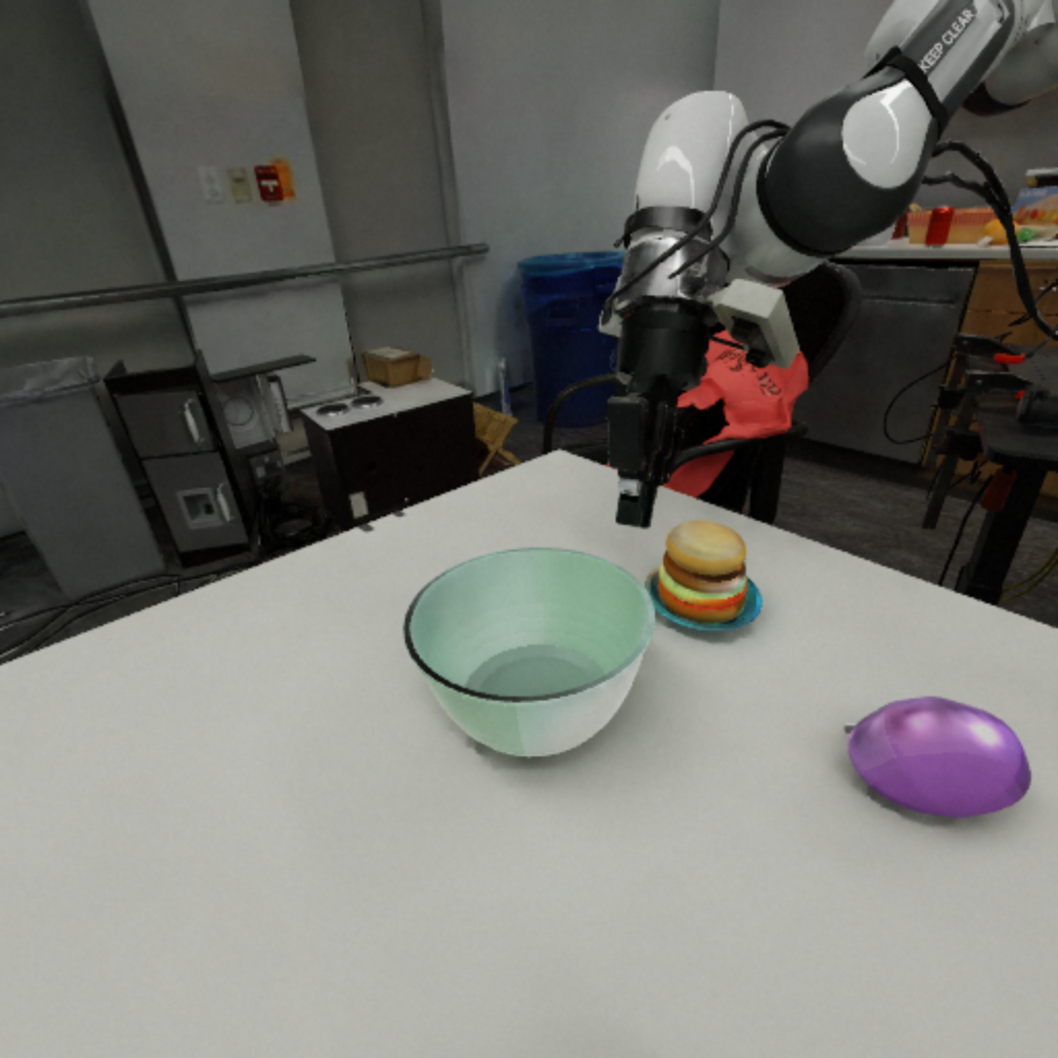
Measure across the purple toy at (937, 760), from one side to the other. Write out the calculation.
Physical span ≈ 6.2 cm
Edges: (937, 696), (937, 816)
Apparent span = 816 - 696 = 120 px
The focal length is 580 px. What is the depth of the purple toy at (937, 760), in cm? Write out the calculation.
Distance from the camera = focal length × physical span / apparent span = 580 × 6.2 / 120 = 30.0 cm
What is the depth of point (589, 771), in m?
0.362
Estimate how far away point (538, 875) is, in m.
0.308
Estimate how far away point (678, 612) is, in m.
0.471
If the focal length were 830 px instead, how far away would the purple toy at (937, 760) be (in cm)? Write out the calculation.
Distance from the camera = focal length × physical span / apparent span = 830 × 6.2 / 120 = 42.9 cm
